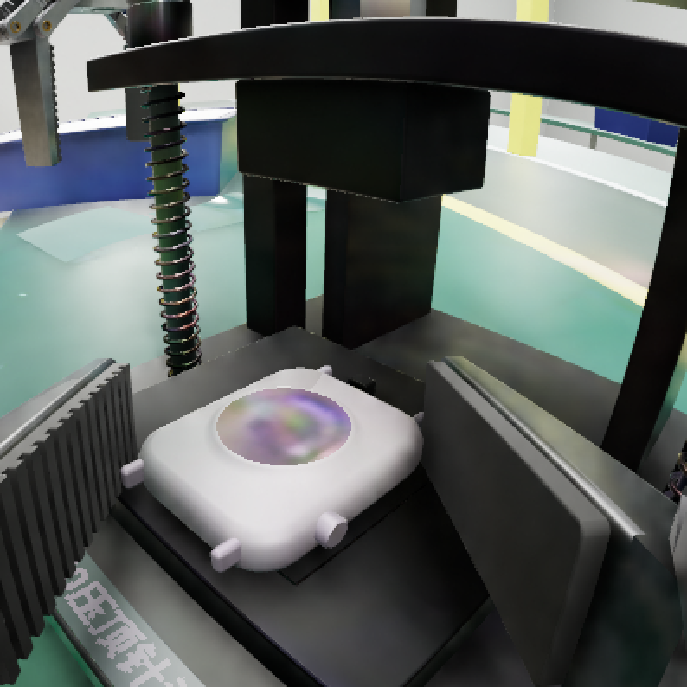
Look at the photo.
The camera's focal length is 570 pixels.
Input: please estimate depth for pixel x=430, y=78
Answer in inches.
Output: 2.7 in.
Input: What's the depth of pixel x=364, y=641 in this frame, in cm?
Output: 7.8 cm.
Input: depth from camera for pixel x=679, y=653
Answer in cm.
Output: 3.3 cm.
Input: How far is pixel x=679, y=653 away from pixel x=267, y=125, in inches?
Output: 3.7 in.
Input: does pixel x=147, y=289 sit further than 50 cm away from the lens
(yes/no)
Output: No.
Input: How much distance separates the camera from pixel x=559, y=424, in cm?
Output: 6.9 cm.
